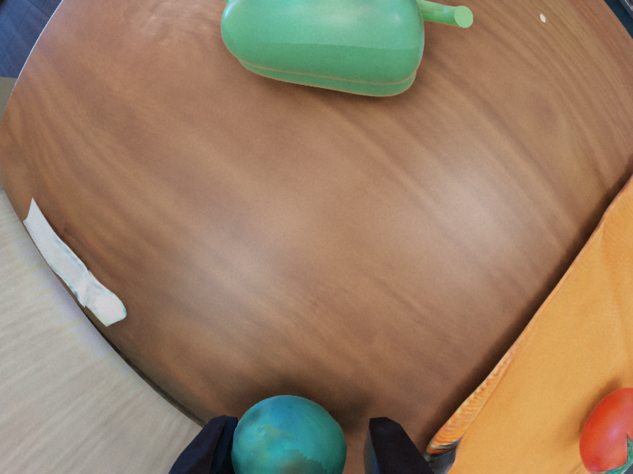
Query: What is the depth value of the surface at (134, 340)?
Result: Roughly 117 mm.
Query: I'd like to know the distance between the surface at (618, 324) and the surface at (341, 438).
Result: Estimated: 164 mm.
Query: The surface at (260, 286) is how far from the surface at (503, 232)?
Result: Somewhere around 95 mm.
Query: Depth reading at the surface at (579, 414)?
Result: The depth is 104 mm.
